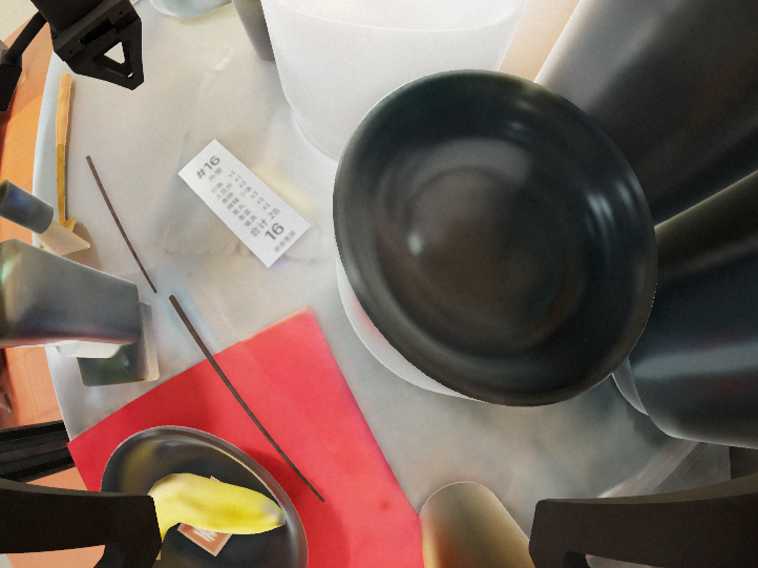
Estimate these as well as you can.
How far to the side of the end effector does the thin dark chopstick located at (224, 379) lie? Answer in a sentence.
Lining my fingers up with the thin dark chopstick located at (224, 379) takes a sideways move of 11.7 cm to the left.
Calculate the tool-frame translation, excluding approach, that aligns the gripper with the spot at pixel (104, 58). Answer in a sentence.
The in-plane displacement from the gripper axis to the spot at pixel (104, 58) amounts to 23.1 cm to the left and 28.9 cm up.
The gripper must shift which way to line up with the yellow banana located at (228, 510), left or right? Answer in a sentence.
Relative to the gripper, the yellow banana is on the left.
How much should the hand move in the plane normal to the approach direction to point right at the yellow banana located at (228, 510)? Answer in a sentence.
In gripper coordinates, pointing the fingers straight at the yellow banana located at (228, 510) calls for a shift of 10.5 cm to the left and 10.9 cm down.
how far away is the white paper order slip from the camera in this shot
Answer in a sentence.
The scene depth at the white paper order slip is 33.4 cm.
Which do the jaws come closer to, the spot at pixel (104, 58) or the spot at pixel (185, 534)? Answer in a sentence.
Between the spot at pixel (104, 58) and the spot at pixel (185, 534), the end effector is closest to the spot at pixel (185, 534).
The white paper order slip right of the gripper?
no
